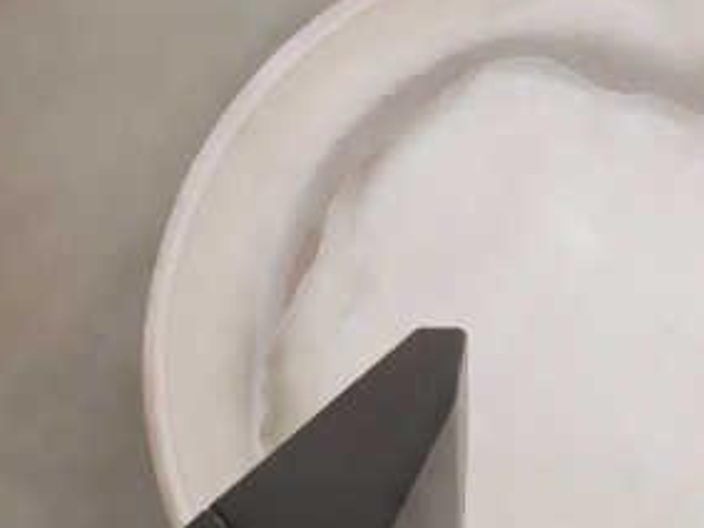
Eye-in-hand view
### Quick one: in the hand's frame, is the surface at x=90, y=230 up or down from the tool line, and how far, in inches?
down by 1.9

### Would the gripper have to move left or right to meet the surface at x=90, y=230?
left

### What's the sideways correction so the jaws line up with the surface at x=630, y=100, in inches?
right by 0.4

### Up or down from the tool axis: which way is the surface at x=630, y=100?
down

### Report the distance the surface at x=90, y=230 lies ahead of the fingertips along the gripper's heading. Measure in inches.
5.1

